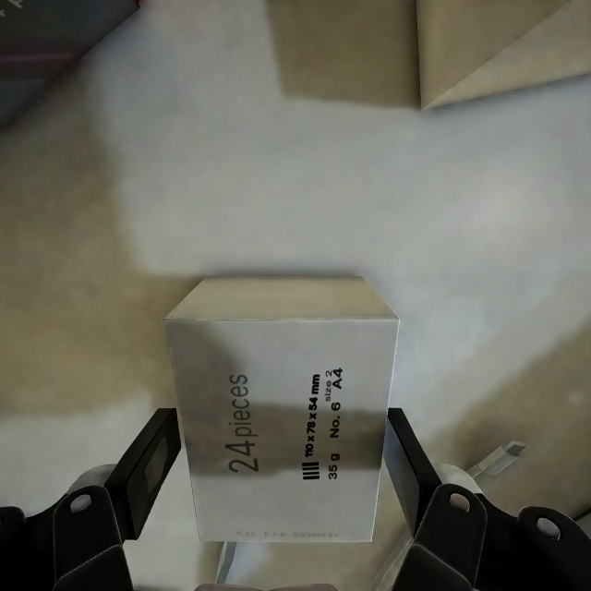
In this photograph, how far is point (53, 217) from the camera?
0.137 metres

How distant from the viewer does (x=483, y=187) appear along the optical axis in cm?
13.3

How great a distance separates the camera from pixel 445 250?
0.143m

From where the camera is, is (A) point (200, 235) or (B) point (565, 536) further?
(A) point (200, 235)

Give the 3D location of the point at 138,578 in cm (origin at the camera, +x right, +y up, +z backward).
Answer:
(-12.0, -21.8, -22.0)

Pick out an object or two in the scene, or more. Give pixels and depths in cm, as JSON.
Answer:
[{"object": "short white cable", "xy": [491, 464], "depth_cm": 16.4}, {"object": "small box", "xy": [267, 417], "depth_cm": 10.5}]

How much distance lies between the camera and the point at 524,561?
0.067 meters

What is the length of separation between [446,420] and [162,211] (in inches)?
7.82

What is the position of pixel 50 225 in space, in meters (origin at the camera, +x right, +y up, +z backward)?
(-0.118, 0.034, -0.138)

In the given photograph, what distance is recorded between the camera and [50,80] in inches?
4.61

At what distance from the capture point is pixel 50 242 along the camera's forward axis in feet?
0.460

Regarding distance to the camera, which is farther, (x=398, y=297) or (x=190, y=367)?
(x=398, y=297)

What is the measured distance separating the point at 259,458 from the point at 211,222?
0.347ft

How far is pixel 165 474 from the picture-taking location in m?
0.109

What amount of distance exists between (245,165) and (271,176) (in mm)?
13

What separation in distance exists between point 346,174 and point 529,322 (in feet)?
0.418

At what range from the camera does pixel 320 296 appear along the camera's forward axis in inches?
4.49

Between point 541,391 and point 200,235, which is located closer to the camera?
point 200,235
